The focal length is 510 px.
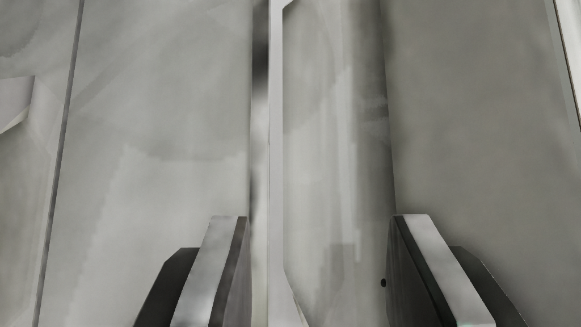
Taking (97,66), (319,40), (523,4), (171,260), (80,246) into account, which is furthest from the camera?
(97,66)

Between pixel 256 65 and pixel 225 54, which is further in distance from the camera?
pixel 225 54

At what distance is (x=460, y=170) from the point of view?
0.108 meters

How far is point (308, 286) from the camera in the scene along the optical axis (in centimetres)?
15.1

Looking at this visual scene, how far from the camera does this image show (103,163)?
231 millimetres

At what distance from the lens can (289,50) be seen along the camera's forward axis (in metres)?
0.182

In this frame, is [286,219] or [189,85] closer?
[286,219]

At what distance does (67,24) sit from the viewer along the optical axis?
0.289 meters

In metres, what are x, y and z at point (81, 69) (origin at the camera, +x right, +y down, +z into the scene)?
(-0.108, -0.049, 0.266)

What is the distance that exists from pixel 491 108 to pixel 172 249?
12.7 centimetres

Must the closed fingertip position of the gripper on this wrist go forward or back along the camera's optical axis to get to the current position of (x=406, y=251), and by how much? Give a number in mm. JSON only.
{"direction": "back", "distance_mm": 19}

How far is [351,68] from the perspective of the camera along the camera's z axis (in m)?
0.163

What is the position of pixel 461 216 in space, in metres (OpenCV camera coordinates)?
(0.035, 0.011, 0.105)

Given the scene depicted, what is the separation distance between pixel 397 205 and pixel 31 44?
0.913ft

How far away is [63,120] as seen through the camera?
0.261m

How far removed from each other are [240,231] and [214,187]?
0.101 m

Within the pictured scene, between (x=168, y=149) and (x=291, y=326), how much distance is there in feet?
0.326

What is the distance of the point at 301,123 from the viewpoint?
0.556 ft

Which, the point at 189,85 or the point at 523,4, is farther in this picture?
the point at 189,85

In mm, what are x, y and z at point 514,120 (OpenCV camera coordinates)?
(46, -9, 104)

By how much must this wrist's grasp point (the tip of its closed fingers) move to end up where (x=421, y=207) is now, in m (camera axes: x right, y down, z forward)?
(0.023, -0.008, 0.011)

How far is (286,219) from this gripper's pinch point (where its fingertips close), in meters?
0.063

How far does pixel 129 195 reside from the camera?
21.4cm

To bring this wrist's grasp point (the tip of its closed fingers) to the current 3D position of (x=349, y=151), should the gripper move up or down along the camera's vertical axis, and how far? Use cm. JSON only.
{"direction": "up", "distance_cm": 2.1}

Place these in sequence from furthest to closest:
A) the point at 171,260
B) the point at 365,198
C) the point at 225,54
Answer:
the point at 225,54 > the point at 365,198 > the point at 171,260

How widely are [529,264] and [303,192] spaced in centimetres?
7.8

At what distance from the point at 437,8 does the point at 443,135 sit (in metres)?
0.032
